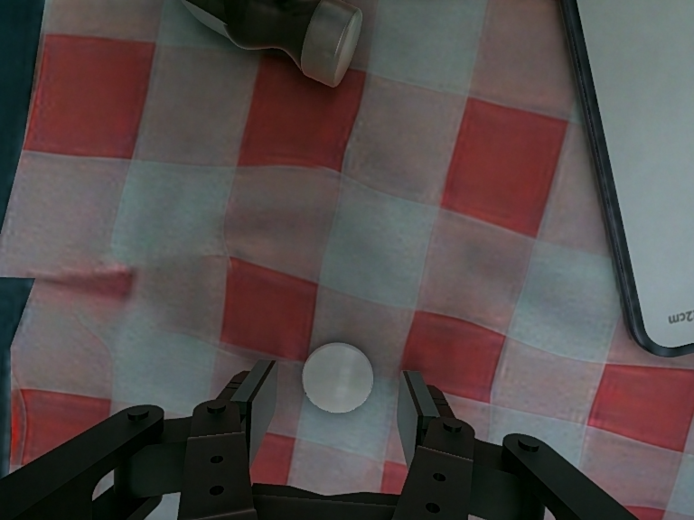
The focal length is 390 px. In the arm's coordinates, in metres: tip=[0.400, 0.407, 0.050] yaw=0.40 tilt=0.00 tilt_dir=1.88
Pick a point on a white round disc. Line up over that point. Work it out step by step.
White round disc: at (332, 391)
Going straight down, the gripper lands at: (338, 381)
Error right in the image ~ -0.002 m
Error up in the image ~ -0.005 m
Image right, in the arm's axes = (cos(yaw), sin(yaw)) = (cos(0.40), sin(0.40)) = (0.921, 0.389)
Image up, in the arm's axes = (-sin(yaw), cos(yaw)) = (-0.389, 0.921)
Move = error right * image right + error up * image up = -0.002 * (0.921, 0.389) + (-0.005) * (-0.389, 0.921) = (0.000, -0.005) m
Goal = tip + move = (0.400, 0.407) + (0.000, -0.005) = (0.400, 0.402) m
Distance to move = sqrt(0.000**2 + (-0.005)**2) = 0.005 m
Lined up before the move (within 0.02 m)? 0.005 < 0.02, so yes
